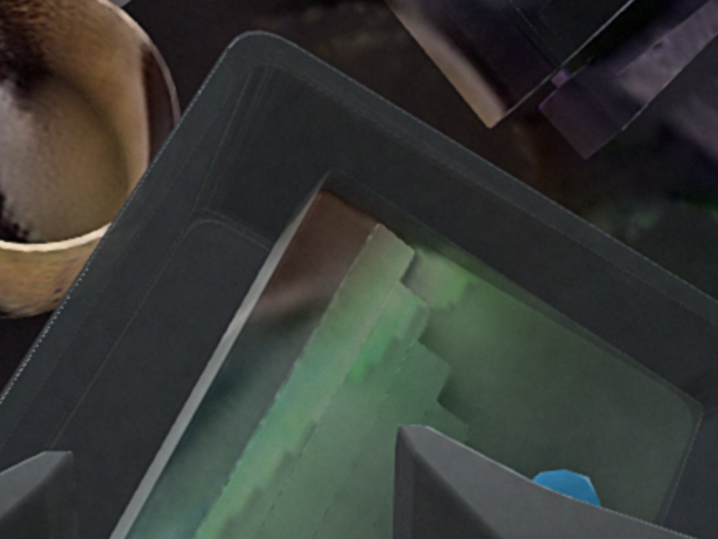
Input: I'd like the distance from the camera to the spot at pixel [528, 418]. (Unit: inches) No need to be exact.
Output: 12
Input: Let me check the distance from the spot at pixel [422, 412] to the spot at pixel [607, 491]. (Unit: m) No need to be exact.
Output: 0.04
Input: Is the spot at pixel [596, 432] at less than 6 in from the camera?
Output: Nope
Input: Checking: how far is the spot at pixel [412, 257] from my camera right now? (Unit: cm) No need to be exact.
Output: 31
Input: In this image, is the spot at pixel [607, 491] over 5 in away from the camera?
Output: Yep
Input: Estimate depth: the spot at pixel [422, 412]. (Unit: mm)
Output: 302
